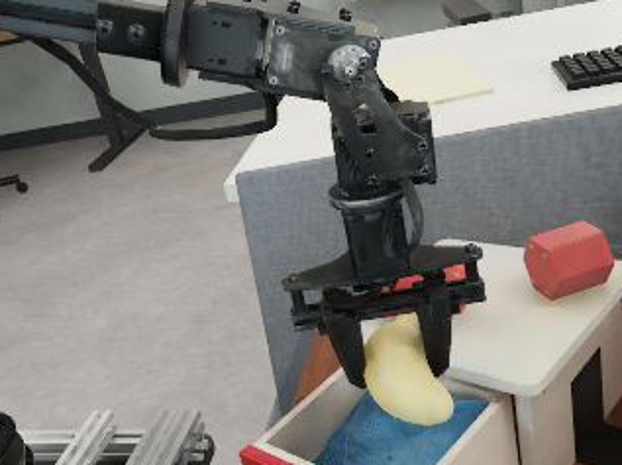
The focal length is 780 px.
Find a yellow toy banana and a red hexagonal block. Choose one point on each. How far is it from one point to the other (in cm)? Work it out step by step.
Yellow toy banana: at (413, 395), depth ≈ 37.6 cm
Red hexagonal block: at (587, 256), depth ≈ 48.6 cm
Gap across the image ≈ 14.6 cm
Depth gap = 48.6 − 37.6 = 11.0 cm
Total distance = √(gap across the image² + depth gap²) = √(14.6² + 11.0²) = 18.3 cm
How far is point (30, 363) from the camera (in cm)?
223.5
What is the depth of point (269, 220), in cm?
75.5
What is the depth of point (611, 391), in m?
0.541
